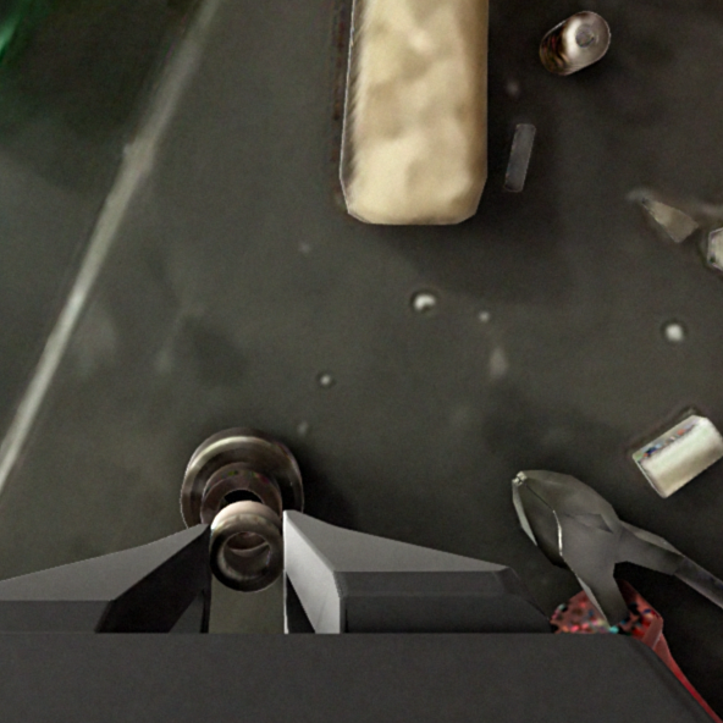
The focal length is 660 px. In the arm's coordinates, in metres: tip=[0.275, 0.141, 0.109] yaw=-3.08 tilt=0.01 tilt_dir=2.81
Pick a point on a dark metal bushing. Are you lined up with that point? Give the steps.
Dark metal bushing: pixel (237, 479)
Going straight down, the gripper lands at: (250, 479)
Gap right in the picture ≈ -0.003 m
Gap up in the picture ≈ 0.008 m
Picture right, in the arm's axes = (cos(yaw), sin(yaw)) = (cos(-3.08), sin(-3.08)) = (-0.998, -0.062)
Picture up, in the arm's axes = (-sin(yaw), cos(yaw)) = (0.062, -0.998)
Move = gap right × picture right + gap up × picture up = -0.003 × (-0.998, -0.062) + 0.008 × (0.062, -0.998) = (0.003, -0.008) m
Target = tip + move = (0.275, 0.141) + (0.003, -0.008) = (0.278, 0.133) m
Length of the move = √(0.003² + (-0.008)²) = 0.009 m
Lined up (within 0.02 m)? 0.009 < 0.02, so yes
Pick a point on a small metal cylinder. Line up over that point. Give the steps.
Small metal cylinder: pixel (589, 36)
Going straight down, the gripper lands at: (250, 479)
Gap right in the picture ≈ 0.078 m
Gap up in the picture ≈ 0.108 m
Picture right, in the arm's axes = (cos(yaw), sin(yaw)) = (cos(-3.08), sin(-3.08)) = (-0.998, -0.062)
Picture up, in the arm's axes = (-sin(yaw), cos(yaw)) = (0.062, -0.998)
Move = gap right × picture right + gap up × picture up = 0.078 × (-0.998, -0.062) + 0.108 × (0.062, -0.998) = (-0.071, -0.113) m
Target = tip + move = (0.275, 0.141) + (-0.071, -0.113) = (0.204, 0.028) m
Length of the move = √((-0.071)² + (-0.113)²) = 0.133 m
Lined up to begin with (within 0.02 m)? 0.133 ≥ 0.02, so no
